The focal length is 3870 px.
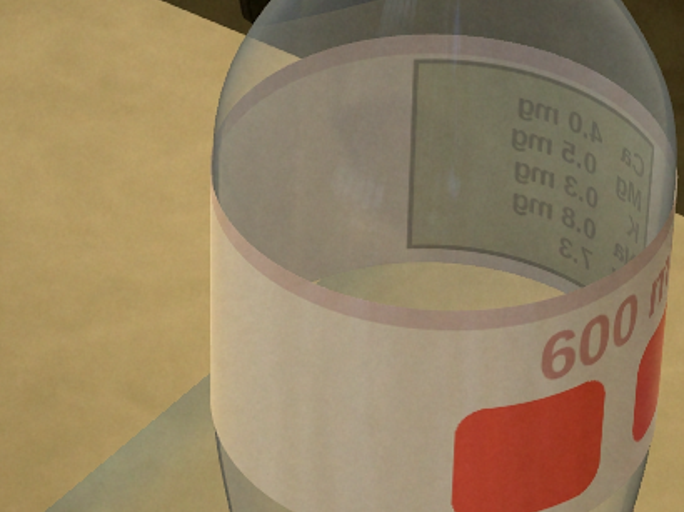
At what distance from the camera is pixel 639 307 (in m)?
0.561

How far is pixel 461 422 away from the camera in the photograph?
0.555 meters

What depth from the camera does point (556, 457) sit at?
1.851 ft

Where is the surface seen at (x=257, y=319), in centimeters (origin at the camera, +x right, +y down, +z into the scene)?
(-1.2, 0.9, 56.0)

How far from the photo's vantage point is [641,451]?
0.583 metres

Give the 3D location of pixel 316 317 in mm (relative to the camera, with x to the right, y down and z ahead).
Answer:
(-4, 9, 550)

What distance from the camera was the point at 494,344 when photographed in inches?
21.52

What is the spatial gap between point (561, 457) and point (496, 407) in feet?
0.055

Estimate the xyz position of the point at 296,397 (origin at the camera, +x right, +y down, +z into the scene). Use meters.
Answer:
(-0.007, 0.021, 0.561)

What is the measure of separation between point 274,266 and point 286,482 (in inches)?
1.54

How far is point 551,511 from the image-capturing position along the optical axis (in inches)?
22.46

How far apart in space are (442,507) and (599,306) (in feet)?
0.128

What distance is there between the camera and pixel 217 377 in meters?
0.582

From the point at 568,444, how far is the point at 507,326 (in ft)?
0.091

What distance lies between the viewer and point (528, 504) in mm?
567

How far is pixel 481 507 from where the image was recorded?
0.565 m

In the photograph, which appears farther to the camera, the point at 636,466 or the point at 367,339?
the point at 636,466

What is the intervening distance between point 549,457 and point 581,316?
0.99 inches
